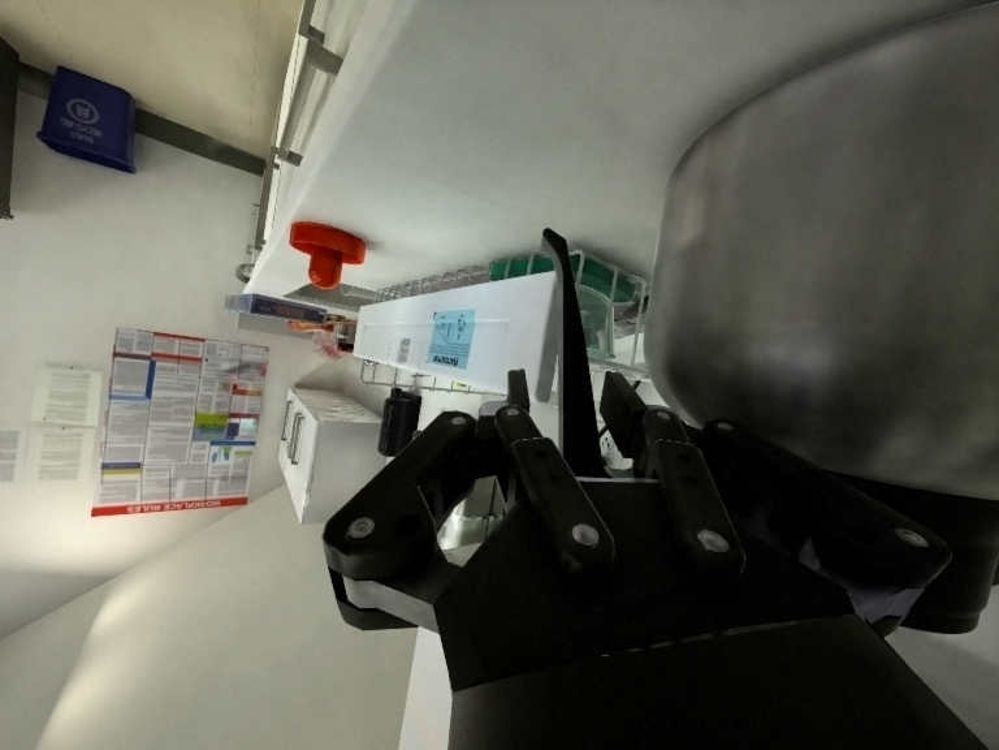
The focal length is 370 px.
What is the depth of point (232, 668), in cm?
125.7
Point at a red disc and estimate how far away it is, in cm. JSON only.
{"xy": [311, 241], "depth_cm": 36.4}
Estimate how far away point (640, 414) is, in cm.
13.5
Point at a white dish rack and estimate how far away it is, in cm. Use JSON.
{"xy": [467, 345], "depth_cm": 36.1}
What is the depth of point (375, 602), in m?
0.081
